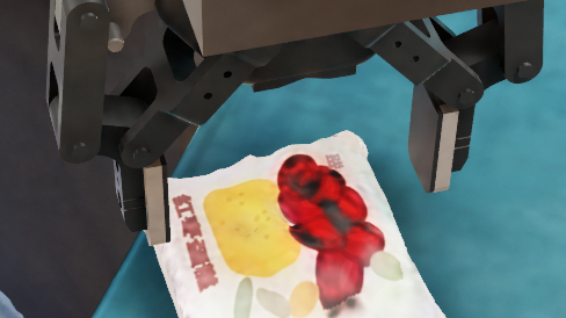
(1) In this image, which is closer: the white wrapped snack packet at x=317, y=312 or point x=397, y=137?
Solution: Checking the white wrapped snack packet at x=317, y=312 against point x=397, y=137, the one with less depth is the white wrapped snack packet at x=317, y=312.
(2) Camera distance of point x=8, y=12?
Solution: In this image, the depth of point x=8, y=12 is roughly 72.3 centimetres.
(3) which of point x=113, y=80 and point x=297, y=216 does the camera see from farther away
Solution: Seen from the camera, of point x=113, y=80 and point x=297, y=216 the further one is point x=113, y=80.
(4) How far does the white wrapped snack packet at x=317, y=312 sit from point x=48, y=92?
Solution: The real-world distance between point x=48, y=92 and the white wrapped snack packet at x=317, y=312 is approximately 12.0 centimetres.
(5) please estimate depth for point x=552, y=287
Solution: Relative to the camera, point x=552, y=287 sits at a depth of 55.8 centimetres.
(6) Tell me the distance from the viewpoint to point x=48, y=92.
Solution: Measured from the camera, point x=48, y=92 is 46.8 centimetres away.
